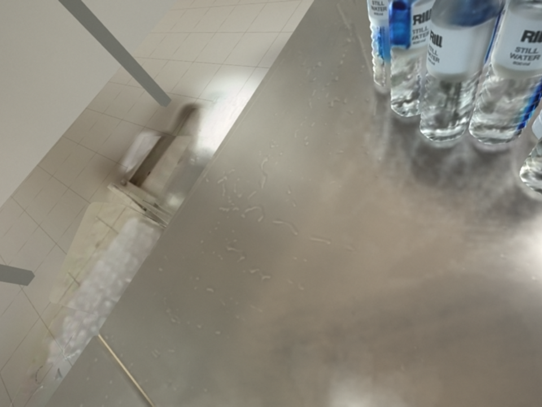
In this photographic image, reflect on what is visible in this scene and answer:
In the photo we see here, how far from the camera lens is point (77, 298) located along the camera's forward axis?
1.38 m

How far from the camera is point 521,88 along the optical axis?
0.30 metres

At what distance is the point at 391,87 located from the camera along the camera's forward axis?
434mm

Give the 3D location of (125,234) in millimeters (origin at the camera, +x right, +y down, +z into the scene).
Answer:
(-764, 163, 1450)

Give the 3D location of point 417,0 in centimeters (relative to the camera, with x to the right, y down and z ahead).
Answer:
(15.7, -21.8, 30.0)

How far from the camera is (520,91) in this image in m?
0.30

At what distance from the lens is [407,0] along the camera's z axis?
0.992 feet

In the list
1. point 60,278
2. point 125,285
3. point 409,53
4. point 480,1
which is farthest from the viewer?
point 60,278

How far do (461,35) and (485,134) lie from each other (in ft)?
0.53

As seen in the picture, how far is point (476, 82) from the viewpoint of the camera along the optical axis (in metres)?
0.33

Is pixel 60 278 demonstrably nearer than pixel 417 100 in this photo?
No

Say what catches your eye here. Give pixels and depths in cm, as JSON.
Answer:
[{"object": "labelled bottle", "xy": [450, 26], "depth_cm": 27.0}]

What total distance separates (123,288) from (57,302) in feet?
1.44

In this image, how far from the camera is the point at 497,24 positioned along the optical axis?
27.0 centimetres

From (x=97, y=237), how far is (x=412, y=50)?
65.92 inches

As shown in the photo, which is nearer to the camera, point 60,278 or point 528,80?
point 528,80

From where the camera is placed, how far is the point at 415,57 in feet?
1.18

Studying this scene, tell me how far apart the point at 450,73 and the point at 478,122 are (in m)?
0.11
